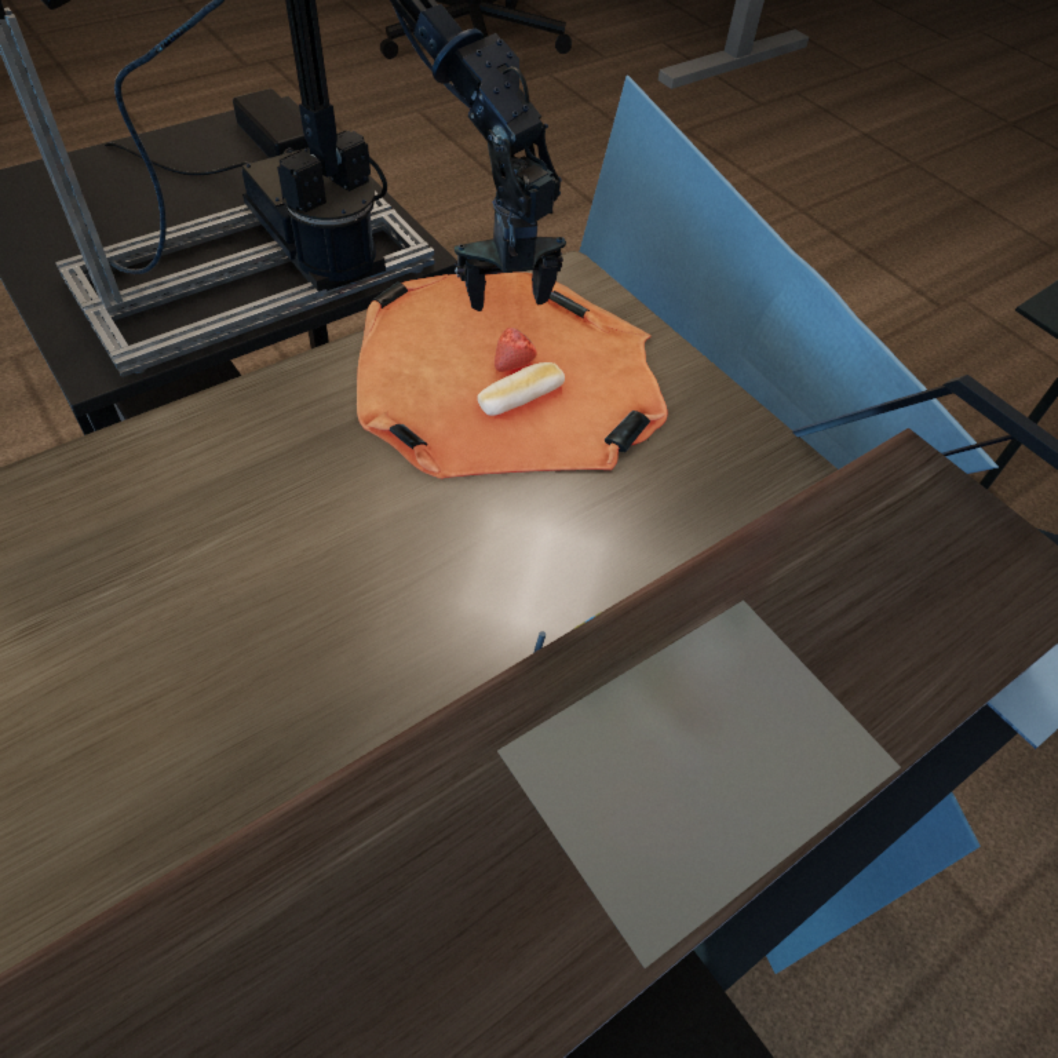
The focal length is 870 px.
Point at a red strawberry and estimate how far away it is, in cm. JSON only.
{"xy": [513, 339], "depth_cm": 85.9}
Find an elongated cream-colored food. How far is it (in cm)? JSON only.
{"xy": [539, 374], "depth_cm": 85.3}
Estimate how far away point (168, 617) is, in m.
0.692
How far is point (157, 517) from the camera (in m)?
0.751
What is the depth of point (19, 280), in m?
0.998
